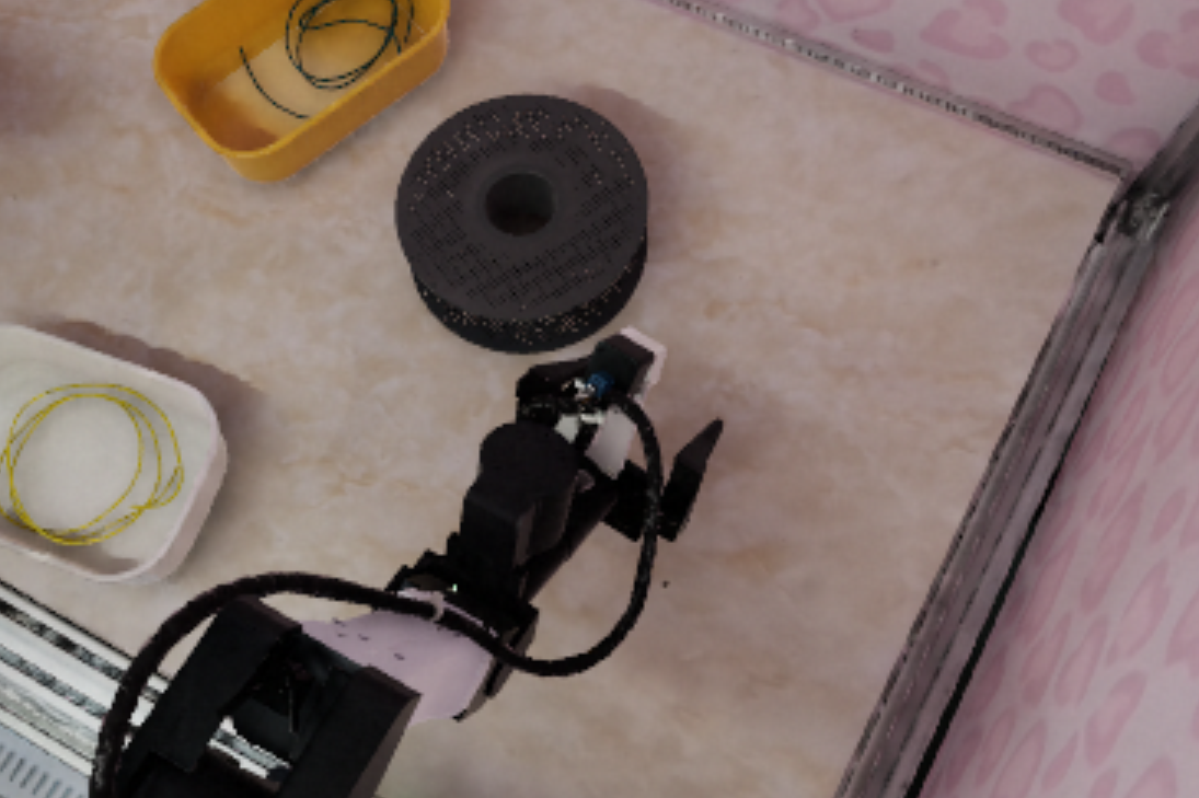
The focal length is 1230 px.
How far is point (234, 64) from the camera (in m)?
1.105
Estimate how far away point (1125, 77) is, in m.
0.942
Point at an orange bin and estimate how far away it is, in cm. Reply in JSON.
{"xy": [218, 116], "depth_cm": 109.0}
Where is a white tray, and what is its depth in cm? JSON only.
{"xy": [8, 359], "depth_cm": 101.3}
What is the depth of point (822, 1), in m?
1.035
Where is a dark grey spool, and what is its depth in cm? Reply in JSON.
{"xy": [553, 165], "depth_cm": 96.8}
